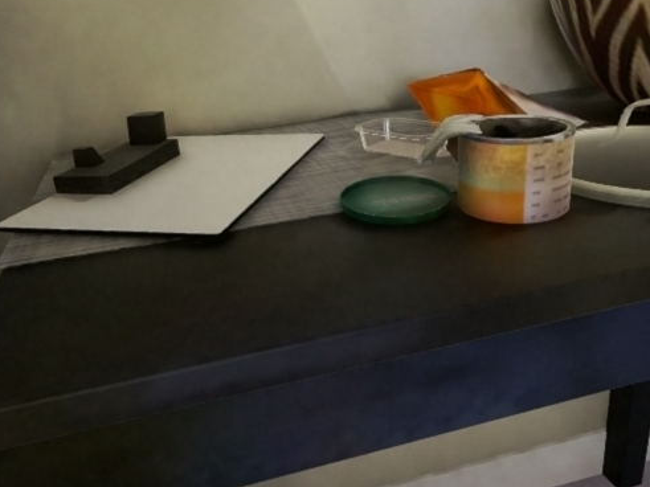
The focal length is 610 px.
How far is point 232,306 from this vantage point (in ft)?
1.148

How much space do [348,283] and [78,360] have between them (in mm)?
155

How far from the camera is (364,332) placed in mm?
319

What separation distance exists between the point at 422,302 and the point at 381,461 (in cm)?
78.2

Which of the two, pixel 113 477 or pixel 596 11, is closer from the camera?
pixel 113 477

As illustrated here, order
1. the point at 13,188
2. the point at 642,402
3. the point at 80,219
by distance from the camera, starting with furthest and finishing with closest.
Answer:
the point at 642,402, the point at 13,188, the point at 80,219

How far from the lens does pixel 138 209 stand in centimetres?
49.6

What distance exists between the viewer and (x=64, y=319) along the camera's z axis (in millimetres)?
350

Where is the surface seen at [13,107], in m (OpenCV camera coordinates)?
(-0.364, -0.159, 0.695)

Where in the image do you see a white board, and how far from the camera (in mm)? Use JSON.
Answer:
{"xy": [125, 203], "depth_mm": 515}

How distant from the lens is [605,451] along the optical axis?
115.9 centimetres

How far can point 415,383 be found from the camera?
35.5 cm

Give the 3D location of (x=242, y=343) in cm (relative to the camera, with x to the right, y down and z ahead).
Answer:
(-4.2, 5.1, 31.3)

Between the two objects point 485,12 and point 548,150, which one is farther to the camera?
point 485,12

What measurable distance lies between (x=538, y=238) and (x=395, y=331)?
141 millimetres

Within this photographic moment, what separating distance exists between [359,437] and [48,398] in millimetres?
172

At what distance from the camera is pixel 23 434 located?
28.5cm

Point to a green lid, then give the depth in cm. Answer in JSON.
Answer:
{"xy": [404, 189], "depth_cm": 50.0}

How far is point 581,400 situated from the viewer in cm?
111.5
